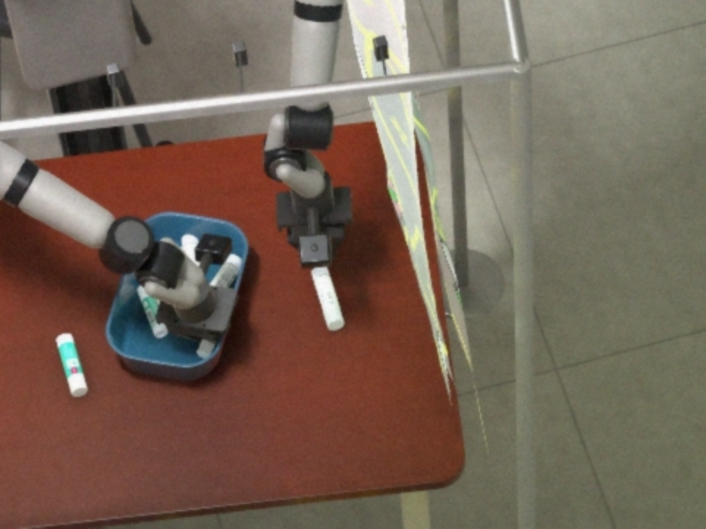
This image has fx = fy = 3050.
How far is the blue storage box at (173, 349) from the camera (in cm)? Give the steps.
Actual span ~ 16.3 cm
Edges: (111, 307), (209, 373)
Span in the image = sqrt((209 - 111)**2 + (373 - 307)**2) = 118 px
Depth = focal length * actual span / span in the image = 3050 * 16.3 / 118 = 421.3 cm
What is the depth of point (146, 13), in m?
5.481
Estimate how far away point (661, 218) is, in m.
5.148
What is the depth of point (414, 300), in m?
4.228
